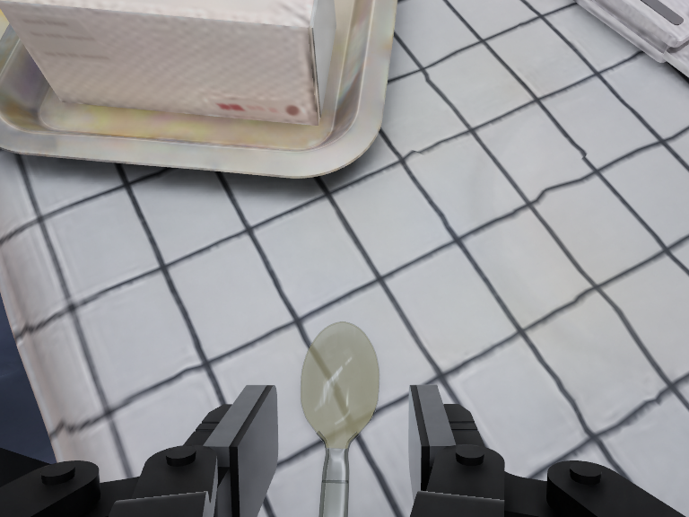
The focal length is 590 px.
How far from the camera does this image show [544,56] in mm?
303

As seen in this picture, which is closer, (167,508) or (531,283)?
(167,508)

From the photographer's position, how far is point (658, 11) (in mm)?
290

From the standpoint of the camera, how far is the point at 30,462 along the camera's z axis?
43.9 cm

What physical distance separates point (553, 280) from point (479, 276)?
3.1cm

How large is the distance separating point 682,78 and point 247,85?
217mm

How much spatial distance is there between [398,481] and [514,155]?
15.5 centimetres

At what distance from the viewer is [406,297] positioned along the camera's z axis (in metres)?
0.244

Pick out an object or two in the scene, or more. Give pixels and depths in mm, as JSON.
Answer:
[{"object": "silver metal tray", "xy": [365, 28], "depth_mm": 294}, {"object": "translucent spoon", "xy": [330, 372], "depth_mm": 226}]

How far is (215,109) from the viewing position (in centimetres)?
28.3

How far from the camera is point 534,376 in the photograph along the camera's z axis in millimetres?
226

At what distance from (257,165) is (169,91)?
60mm

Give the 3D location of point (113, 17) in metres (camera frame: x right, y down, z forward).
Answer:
(-0.092, -0.096, 0.244)

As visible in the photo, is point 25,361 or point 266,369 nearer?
point 266,369

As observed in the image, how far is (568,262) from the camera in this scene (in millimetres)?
248

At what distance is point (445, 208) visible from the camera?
10.32 inches

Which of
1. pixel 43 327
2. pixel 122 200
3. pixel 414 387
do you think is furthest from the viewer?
pixel 122 200

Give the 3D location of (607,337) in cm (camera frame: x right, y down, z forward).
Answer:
(10.5, 3.2, 23.1)
